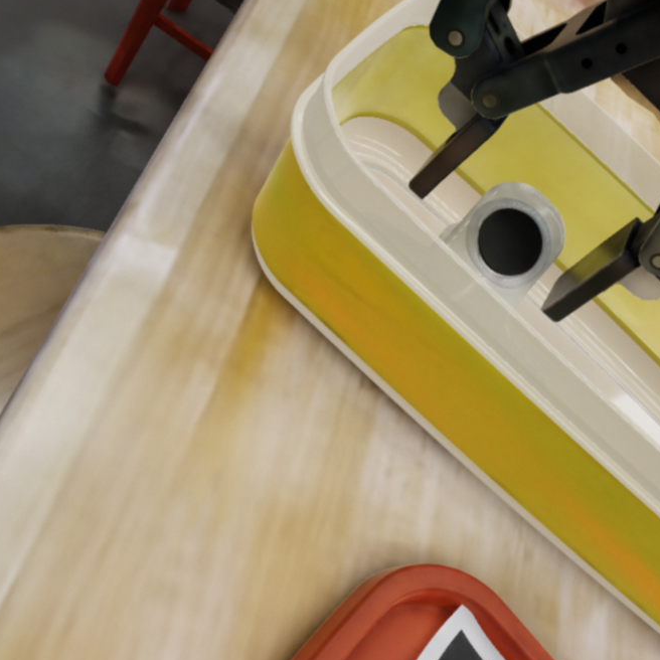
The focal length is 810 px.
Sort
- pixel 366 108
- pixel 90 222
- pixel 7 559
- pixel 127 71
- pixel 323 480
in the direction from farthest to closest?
pixel 127 71 → pixel 90 222 → pixel 366 108 → pixel 323 480 → pixel 7 559

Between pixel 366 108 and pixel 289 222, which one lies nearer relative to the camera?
pixel 289 222

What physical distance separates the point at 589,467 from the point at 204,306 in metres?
0.121

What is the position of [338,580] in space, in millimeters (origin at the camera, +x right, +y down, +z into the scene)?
(2, 70, 227)

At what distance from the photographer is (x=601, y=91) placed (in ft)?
1.404

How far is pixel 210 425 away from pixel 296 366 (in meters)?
0.036

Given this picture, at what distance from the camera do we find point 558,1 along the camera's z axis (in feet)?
1.478

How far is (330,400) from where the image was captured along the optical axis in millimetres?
252

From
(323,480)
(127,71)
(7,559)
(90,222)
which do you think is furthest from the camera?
(127,71)

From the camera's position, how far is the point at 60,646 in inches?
7.35

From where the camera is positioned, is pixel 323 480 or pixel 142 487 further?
pixel 323 480

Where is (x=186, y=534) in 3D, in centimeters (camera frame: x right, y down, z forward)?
(-3.7, 5.3, 21.2)

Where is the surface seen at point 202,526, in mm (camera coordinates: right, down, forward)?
(-33, 52, 215)

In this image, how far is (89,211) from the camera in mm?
1384

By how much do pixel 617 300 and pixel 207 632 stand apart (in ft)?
0.654

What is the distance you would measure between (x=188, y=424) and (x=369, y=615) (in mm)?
71

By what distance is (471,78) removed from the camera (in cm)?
22.1

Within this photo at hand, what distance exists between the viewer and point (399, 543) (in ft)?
0.792

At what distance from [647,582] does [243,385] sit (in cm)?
13.7

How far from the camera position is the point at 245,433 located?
0.233m

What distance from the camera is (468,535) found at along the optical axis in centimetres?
25.5

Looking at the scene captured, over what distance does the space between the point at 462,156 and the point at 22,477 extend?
14.7 centimetres

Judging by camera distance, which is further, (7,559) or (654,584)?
(654,584)
